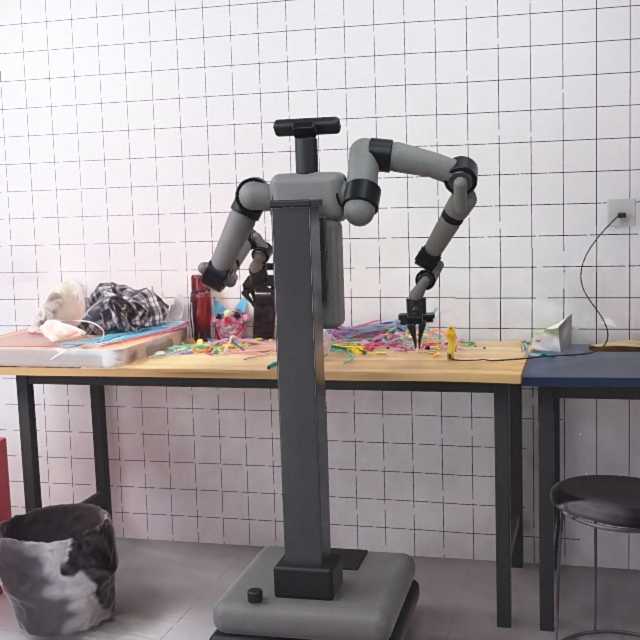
In camera coordinates, the white carton @ column 560, row 331 has a depth of 10.1 ft.
When the black stool @ column 620, row 503 and the storage tray @ column 99, row 355 are compared by distance to the camera, the closer is the black stool.
In this photo, of the crumpled plaid shirt @ column 119, row 309 and the waste bin @ column 51, row 545, the one closer to the camera is the waste bin.
